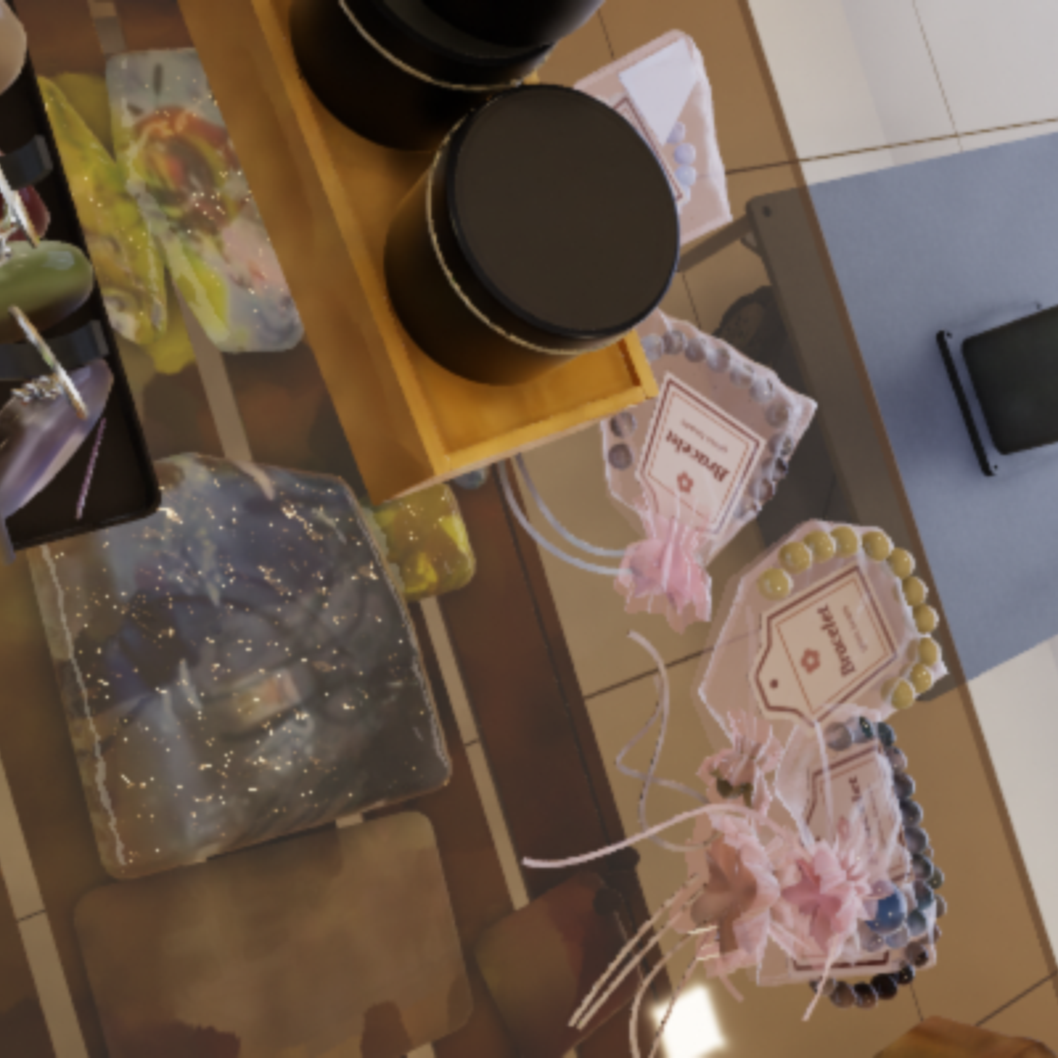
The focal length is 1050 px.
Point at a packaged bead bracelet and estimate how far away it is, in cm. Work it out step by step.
Pixel: (768, 675)
Opposite edges: (732, 577), (838, 714)
Size in the image = sqrt((838 - 732)^2 + (714 - 577)^2) = 173 px
Actual size ≈ 5.8 cm
Depth = focal length * actual size / size in the image = 1050 * 5.8 / 173 = 35.2 cm
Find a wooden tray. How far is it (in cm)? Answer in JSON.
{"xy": [326, 226], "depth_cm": 28.8}
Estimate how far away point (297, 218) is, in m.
0.303
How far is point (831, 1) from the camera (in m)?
1.635
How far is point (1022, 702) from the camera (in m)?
1.575
